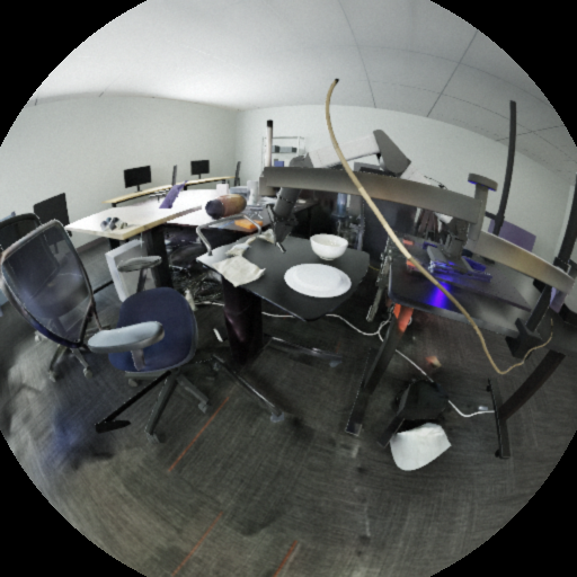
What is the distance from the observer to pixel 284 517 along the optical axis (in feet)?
1.673

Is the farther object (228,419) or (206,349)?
(206,349)

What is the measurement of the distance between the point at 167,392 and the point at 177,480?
414mm

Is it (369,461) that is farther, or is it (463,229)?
(369,461)

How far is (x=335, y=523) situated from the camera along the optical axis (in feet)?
1.580

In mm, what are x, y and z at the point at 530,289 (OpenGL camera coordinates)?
(984, -2, -511)

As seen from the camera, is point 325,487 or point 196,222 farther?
point 196,222

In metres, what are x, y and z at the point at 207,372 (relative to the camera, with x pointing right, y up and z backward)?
(-0.447, -0.466, -1.114)

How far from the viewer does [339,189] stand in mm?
196

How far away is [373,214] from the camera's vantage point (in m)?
2.042

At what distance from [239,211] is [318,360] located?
52.86 inches

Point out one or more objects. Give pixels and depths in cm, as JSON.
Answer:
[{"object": "office chair", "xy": [153, 349], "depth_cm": 59.5}, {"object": "white bowl", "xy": [325, 248], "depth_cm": 69.6}, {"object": "wrinkled paper", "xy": [237, 269], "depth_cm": 64.7}, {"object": "white plate", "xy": [303, 283], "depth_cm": 58.6}]

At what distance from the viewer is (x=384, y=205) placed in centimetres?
194.8

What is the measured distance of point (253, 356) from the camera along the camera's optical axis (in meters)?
1.108

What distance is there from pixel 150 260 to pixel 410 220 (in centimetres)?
218.1

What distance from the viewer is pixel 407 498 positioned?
1.724ft

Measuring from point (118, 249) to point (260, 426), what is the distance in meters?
1.674

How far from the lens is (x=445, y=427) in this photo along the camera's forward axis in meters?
0.793
